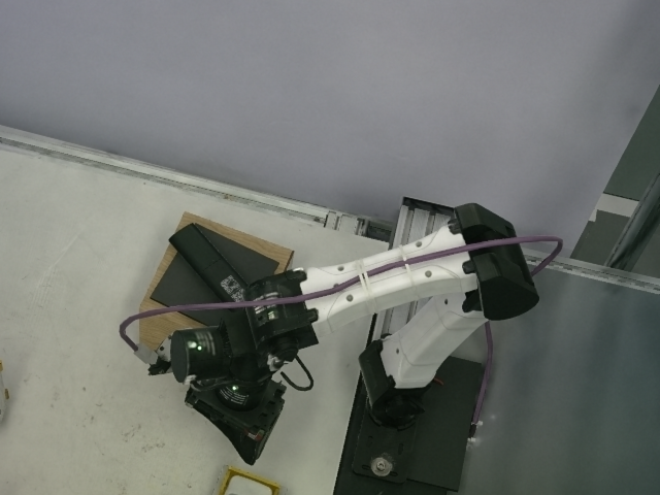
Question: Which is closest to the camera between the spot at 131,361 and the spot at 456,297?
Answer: The spot at 456,297.

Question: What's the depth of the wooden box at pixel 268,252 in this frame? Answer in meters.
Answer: 1.94 metres.

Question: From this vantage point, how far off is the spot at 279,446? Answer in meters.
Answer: 1.94 metres.

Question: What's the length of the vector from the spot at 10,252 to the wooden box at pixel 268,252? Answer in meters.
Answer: 0.36 metres.

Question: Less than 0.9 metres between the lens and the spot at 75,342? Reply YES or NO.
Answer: NO.

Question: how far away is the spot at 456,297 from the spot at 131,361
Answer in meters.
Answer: 0.49 metres.

